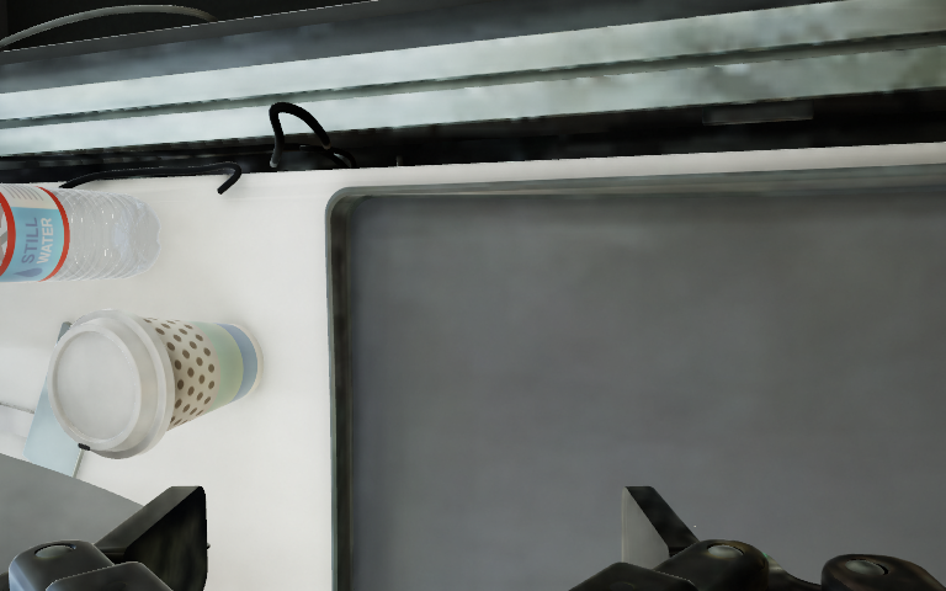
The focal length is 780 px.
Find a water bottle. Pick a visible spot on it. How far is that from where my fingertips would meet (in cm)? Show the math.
Where the fingertips would meet: at (417, 511), depth ~ 17.4 cm
Water bottle: at (101, 250), depth ~ 54.7 cm
Ahead = object depth - fingertip depth = 54.7 - 17.4 = 37.3 cm
Right of the fingertips ~ -24.8 cm
Down from the fingertips ~ -8.0 cm
Total distance = sqrt(ahead**2 + right**2 + down**2) = sqrt(37.3**2 + (-24.8)**2 + (-8.0)**2) = 45.5 cm
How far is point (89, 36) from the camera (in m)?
1.584
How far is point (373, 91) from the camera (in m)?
0.686
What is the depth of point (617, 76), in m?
0.602
